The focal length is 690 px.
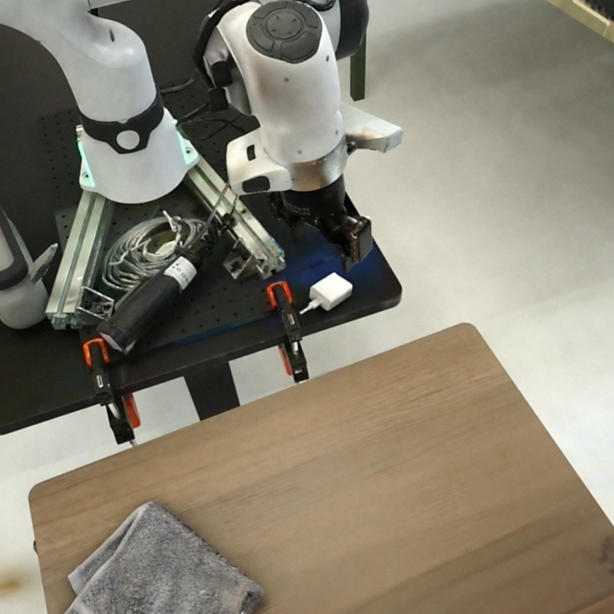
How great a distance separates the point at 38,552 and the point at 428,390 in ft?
1.688

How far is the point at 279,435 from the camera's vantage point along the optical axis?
2.888 feet

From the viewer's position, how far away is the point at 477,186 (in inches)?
84.38

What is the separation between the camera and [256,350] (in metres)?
0.971

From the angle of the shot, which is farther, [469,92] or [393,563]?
[469,92]

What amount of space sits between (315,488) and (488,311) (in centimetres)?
114.4

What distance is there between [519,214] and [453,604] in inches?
59.91

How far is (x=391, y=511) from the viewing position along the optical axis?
2.674 ft

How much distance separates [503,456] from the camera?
85.0 cm

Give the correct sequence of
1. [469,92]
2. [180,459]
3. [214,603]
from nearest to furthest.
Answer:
[214,603] → [180,459] → [469,92]

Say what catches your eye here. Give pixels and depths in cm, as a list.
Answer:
- grey rounded block (2, 269): 94.3 cm
- grey towel (178, 570): 76.5 cm
- white charger (323, 293): 96.7 cm
- black cylinder (142, 316): 92.7 cm

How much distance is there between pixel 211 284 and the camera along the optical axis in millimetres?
1014

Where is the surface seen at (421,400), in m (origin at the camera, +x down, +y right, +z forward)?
(0.122, 0.150, 0.902)

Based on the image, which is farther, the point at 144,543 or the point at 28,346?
the point at 28,346

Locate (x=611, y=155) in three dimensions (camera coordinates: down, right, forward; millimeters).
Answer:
(-486, 975, 2202)

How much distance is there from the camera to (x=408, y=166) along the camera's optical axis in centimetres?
221.4

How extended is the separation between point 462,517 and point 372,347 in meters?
1.004

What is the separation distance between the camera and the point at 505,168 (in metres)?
2.188
